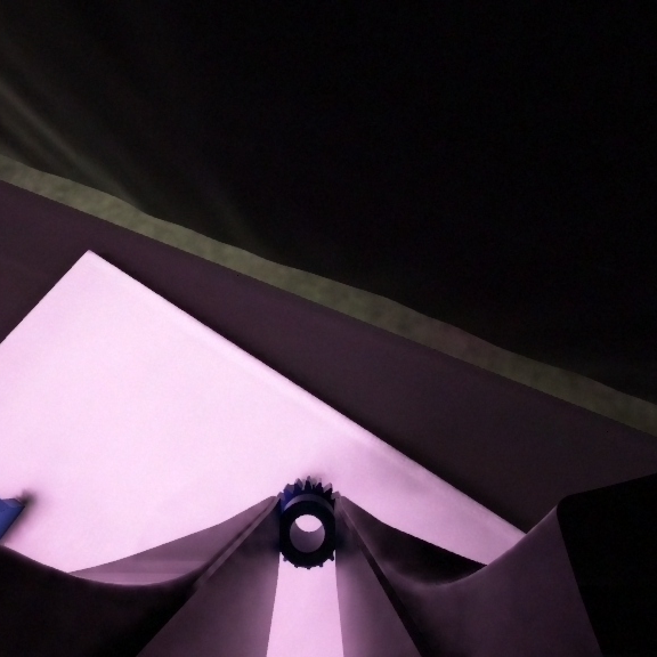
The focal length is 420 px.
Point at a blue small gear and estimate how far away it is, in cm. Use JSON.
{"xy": [293, 543], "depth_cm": 10.4}
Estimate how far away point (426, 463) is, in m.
0.186
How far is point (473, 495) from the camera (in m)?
0.182
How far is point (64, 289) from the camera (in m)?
0.208
